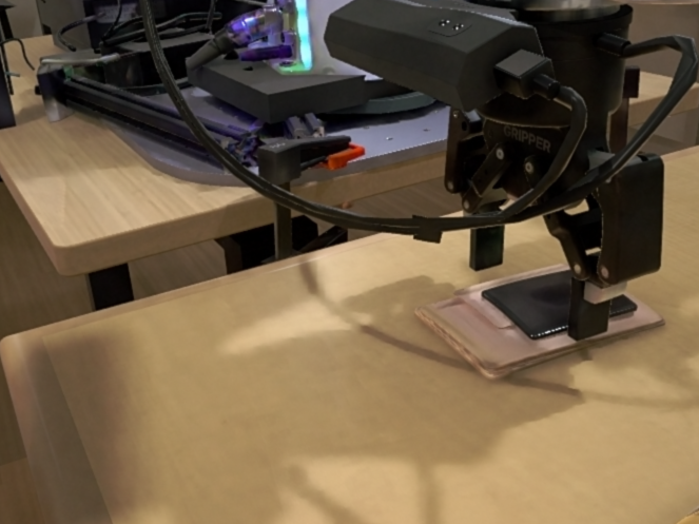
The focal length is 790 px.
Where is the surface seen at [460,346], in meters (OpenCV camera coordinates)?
(0.060, 0.046, 0.437)

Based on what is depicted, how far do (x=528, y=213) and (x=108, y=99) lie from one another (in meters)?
0.577

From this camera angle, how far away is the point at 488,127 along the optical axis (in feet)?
1.470

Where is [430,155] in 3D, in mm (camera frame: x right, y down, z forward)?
(71, -94, 701)

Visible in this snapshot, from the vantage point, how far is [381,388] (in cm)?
41.5

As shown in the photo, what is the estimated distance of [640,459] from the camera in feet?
1.187

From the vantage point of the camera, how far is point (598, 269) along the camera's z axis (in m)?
0.389

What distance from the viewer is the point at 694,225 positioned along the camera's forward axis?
22.81 inches

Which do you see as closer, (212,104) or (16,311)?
(212,104)

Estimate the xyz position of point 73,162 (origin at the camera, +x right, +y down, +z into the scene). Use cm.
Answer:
(-25.9, -9.3, 72.4)

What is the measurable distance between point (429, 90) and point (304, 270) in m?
0.234

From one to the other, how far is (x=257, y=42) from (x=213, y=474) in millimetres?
609

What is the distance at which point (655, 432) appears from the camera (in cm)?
37.8

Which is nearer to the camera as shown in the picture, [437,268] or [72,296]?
[437,268]

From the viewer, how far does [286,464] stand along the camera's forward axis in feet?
1.196

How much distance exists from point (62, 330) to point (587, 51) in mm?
338

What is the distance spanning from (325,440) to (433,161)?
38.0cm

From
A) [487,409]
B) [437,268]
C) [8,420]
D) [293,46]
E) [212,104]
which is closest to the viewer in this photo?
[487,409]

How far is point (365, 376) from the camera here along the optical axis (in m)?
0.425

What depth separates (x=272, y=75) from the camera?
2.428 feet

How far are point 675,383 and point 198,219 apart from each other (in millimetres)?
354

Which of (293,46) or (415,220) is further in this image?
(293,46)

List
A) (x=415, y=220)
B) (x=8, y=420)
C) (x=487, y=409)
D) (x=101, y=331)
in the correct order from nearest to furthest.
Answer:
(x=415, y=220) < (x=487, y=409) < (x=101, y=331) < (x=8, y=420)
